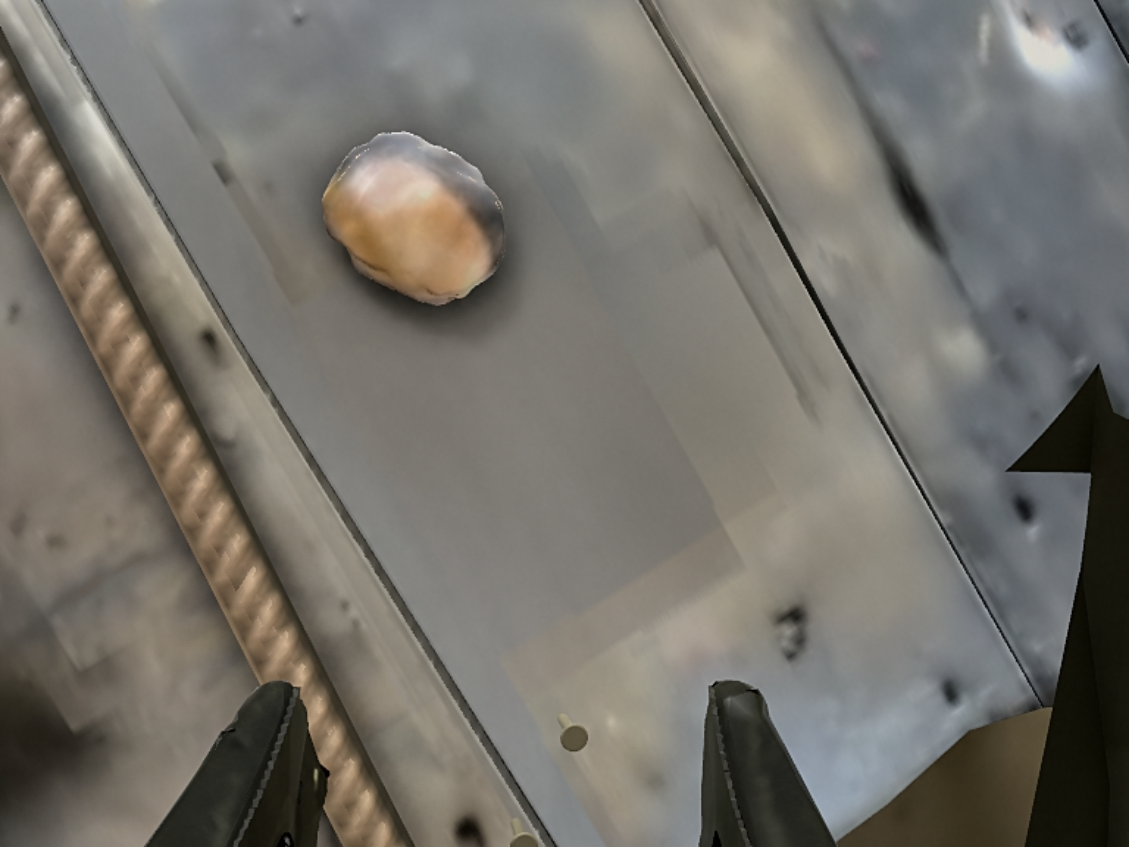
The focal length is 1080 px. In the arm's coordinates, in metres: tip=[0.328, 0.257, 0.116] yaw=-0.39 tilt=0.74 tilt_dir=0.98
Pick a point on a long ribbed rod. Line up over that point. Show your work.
Long ribbed rod: at (105, 309)
Where the gripper would land: (434, 548)
Error right in the image ≈ -0.069 m
Error up in the image ≈ 0.054 m
Image right, in the arm's axes = (cos(yaw), sin(yaw)) = (cos(-0.39), sin(-0.39)) = (0.925, -0.380)
Image up, in the arm's axes = (-sin(yaw), cos(yaw)) = (0.380, 0.925)
Move = error right × image right + error up × image up = -0.069 × (0.925, -0.380) + 0.054 × (0.380, 0.925) = (-0.043, 0.076) m
Target = tip + move = (0.328, 0.257) + (-0.043, 0.076) = (0.285, 0.333) m
Length of the move = √((-0.043)² + 0.076²) = 0.087 m
Lined up already (within 0.02 m)? 0.087 ≥ 0.02, so no
